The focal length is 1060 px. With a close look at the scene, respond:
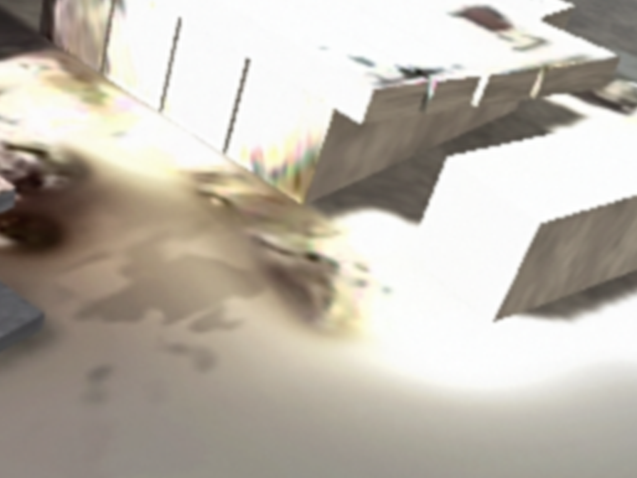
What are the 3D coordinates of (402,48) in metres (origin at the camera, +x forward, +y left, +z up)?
(0.707, -0.054, 0.124)

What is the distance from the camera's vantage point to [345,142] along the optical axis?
70.7 cm

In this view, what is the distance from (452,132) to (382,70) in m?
0.192

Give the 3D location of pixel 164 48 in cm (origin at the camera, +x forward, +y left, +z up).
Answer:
(73.8, 10.7, 13.3)

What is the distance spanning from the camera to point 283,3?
71.8 cm

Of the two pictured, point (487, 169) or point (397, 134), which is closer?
point (487, 169)

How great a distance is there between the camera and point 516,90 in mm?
741

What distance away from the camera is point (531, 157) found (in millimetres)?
681

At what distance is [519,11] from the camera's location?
84.4cm

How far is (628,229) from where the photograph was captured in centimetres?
70.2

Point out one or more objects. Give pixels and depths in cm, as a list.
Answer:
- long rectangular block (526, 243): 62.1 cm

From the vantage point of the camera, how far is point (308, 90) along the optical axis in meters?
0.670

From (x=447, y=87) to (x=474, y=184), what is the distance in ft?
0.267

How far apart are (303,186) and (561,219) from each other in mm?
168

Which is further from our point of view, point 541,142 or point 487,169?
point 541,142

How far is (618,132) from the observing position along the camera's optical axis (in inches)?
29.60

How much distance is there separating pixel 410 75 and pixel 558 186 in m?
0.114

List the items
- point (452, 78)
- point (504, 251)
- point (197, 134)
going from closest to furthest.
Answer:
point (504, 251) → point (452, 78) → point (197, 134)
